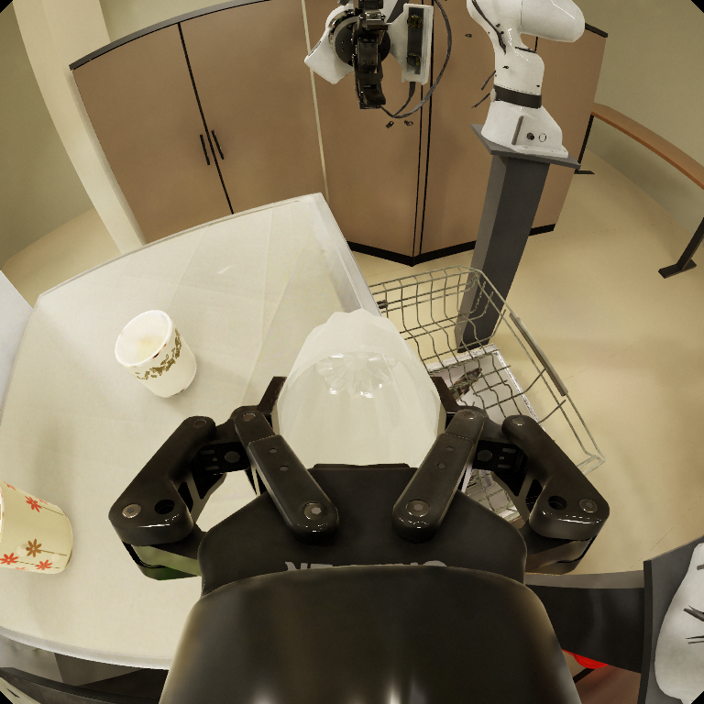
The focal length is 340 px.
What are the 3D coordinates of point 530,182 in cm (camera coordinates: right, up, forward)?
(44.3, 42.0, 68.3)

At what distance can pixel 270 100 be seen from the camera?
1014 mm

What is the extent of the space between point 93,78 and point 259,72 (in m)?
0.63

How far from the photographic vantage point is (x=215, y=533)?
7.1cm

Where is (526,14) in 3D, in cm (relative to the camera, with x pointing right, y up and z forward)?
(34.1, 65.9, 35.1)

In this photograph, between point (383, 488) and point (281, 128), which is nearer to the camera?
point (383, 488)

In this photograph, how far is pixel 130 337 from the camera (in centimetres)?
29.1

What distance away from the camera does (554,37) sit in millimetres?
373

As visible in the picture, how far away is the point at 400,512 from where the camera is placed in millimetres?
72

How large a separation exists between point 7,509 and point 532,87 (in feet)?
3.35

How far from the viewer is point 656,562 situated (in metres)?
0.17

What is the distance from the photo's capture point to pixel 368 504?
8.3 centimetres

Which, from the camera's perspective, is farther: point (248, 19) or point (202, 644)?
point (248, 19)

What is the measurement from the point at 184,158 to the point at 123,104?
0.36 m

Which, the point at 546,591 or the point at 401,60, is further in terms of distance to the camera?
the point at 546,591

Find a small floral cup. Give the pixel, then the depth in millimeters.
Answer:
[170,361], 281 millimeters

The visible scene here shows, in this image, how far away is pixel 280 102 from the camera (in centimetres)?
103.2
